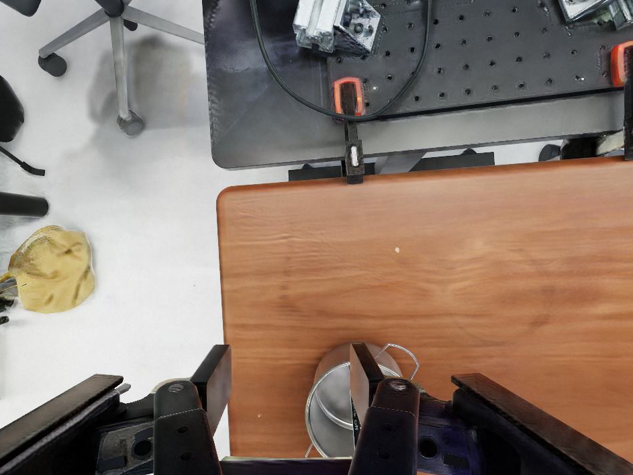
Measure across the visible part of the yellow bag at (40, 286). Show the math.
True size ≈ 24.0 cm
Edges: (12, 255), (62, 311)
Apparent size = √((62 - 12)² + (311 - 255)²) = 75 px
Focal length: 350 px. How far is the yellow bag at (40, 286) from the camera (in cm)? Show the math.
Distance = focal length × true size / apparent size = 350 × 24.0 / 75 = 112.0 cm
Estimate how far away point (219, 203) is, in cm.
38.2
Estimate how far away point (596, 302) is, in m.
0.33
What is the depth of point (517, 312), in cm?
34.1
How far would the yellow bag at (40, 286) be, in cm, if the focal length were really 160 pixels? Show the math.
Distance = focal length × true size / apparent size = 160 × 24.0 / 75 = 51.2 cm
